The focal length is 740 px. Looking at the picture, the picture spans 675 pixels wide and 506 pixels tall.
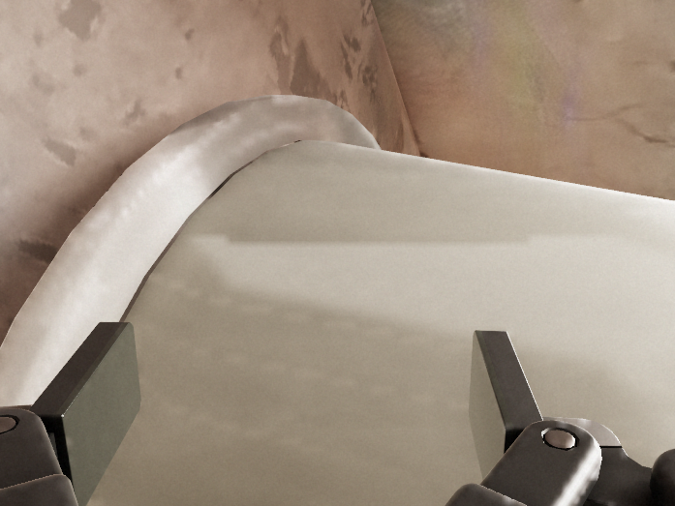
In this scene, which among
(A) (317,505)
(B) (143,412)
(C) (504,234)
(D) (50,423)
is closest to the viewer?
(D) (50,423)

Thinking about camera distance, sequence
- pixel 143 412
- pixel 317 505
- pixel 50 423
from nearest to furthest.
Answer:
pixel 50 423, pixel 317 505, pixel 143 412

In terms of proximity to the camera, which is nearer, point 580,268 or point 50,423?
point 50,423

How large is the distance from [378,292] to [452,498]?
15.8cm

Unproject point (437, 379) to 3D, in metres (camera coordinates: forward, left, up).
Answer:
(0.226, -0.030, -0.038)

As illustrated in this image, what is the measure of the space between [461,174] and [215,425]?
0.16 metres

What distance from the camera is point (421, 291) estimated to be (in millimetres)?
249

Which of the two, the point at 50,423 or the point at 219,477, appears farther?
the point at 219,477

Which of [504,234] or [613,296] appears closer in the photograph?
[613,296]

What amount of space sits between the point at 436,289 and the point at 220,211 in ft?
0.31

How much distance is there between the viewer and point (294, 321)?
9.67 inches

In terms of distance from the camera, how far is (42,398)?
0.420 ft

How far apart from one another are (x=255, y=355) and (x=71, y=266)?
6.9 centimetres

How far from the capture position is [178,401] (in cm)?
23.6

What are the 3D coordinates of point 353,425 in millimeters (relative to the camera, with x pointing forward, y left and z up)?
(221, -5, -51)

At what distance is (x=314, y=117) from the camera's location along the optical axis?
15.18 inches

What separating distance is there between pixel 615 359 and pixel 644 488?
119 mm

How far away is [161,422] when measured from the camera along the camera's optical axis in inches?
9.18

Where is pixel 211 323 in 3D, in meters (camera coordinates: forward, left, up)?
(0.250, 0.042, -0.024)

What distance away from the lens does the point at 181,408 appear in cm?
23.4

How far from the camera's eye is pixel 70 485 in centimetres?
9.6

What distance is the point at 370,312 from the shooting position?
24.5 centimetres

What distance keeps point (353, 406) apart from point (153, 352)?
7.1cm
